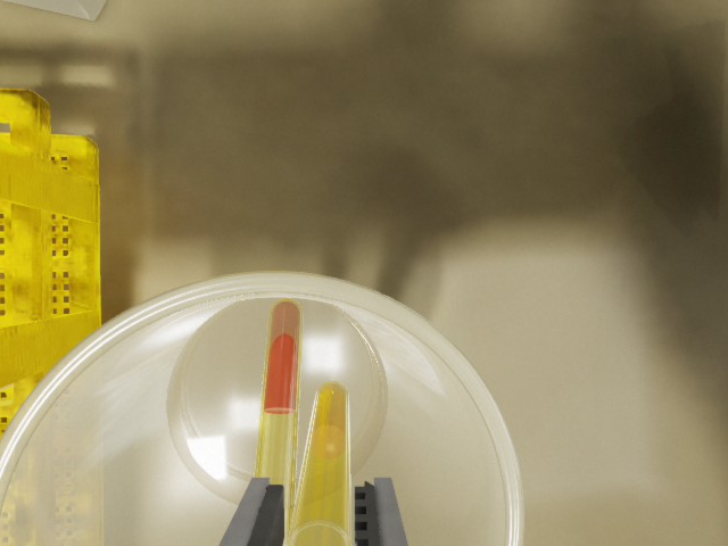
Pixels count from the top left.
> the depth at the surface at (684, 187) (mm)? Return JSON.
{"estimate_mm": 186}
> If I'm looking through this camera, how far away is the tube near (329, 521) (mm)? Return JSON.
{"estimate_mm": 74}
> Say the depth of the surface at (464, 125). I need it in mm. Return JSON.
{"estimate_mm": 166}
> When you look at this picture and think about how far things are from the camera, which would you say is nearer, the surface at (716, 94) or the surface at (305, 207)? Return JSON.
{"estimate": "surface at (305, 207)"}
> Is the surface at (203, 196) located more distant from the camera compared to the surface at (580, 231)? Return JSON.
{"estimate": false}
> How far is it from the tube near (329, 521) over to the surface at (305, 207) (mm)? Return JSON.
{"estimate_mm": 109}
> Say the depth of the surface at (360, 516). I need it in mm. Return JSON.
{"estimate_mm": 69}
